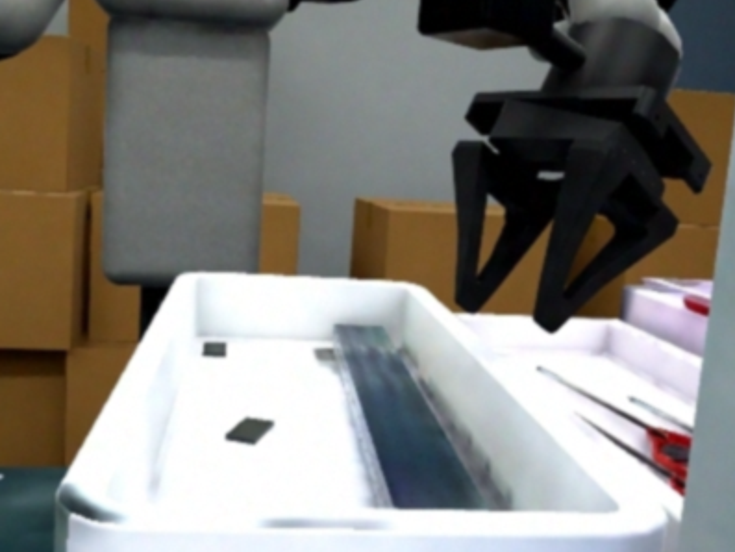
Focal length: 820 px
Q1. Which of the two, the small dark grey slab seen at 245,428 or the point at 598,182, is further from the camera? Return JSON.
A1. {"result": "small dark grey slab seen at 245,428"}

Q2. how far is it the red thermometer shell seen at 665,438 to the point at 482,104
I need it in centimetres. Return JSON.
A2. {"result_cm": 19.3}

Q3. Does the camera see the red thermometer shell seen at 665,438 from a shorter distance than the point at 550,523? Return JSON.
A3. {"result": false}

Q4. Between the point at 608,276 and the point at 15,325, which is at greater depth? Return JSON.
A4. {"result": "point at 15,325"}

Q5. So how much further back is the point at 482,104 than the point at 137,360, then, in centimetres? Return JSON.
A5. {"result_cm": 6.3}

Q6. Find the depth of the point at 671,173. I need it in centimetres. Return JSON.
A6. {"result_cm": 38.7}

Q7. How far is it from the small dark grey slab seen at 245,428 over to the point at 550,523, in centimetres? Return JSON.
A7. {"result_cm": 20.7}

